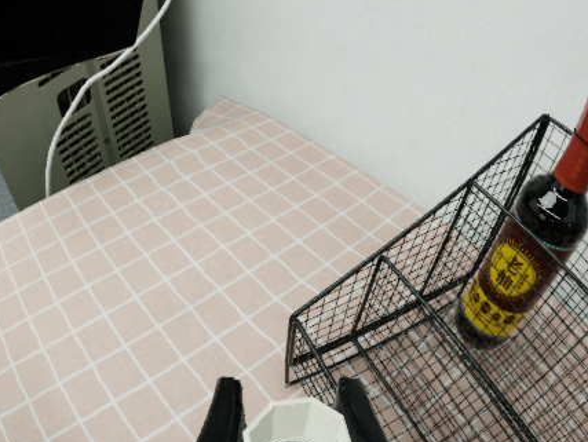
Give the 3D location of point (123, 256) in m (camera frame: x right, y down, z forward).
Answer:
(-0.197, 0.042, 0.456)

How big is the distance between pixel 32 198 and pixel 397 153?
592mm

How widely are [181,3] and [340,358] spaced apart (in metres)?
0.707

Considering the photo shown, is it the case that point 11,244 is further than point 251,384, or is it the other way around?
point 11,244

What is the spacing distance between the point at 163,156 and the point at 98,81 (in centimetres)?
17.7

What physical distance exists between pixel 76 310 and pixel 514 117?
0.508m

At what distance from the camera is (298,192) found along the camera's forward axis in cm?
56.0

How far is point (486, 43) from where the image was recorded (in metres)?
0.378

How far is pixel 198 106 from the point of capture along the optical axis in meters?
0.861

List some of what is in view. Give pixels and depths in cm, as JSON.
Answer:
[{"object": "black wire rack", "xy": [543, 120], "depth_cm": 29.0}, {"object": "seasoning bottle", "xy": [561, 214], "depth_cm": 24.5}]

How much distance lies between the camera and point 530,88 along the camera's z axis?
1.202 ft

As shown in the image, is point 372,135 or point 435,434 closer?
point 435,434

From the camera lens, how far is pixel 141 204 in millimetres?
520

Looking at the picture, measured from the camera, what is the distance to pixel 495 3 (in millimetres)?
348

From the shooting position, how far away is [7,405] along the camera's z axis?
305mm

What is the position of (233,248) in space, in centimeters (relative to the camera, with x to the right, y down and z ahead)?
(-6.9, 3.2, 47.7)

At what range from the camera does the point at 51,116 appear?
0.571 metres

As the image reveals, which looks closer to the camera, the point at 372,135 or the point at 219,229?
the point at 219,229
